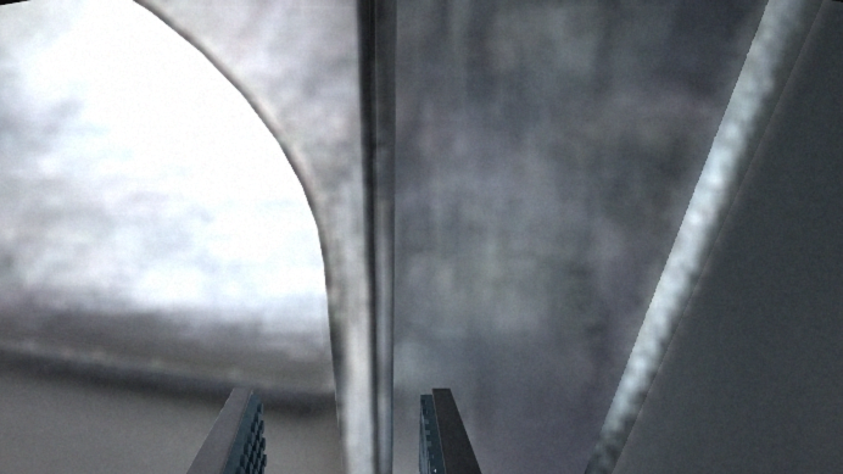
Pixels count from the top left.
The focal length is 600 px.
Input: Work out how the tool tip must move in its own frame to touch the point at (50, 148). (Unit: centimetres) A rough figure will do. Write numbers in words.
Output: eleven centimetres left, then six centimetres up, then nine centimetres forward
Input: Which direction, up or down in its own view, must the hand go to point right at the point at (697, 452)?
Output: down
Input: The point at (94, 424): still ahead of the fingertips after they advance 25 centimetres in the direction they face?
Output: no
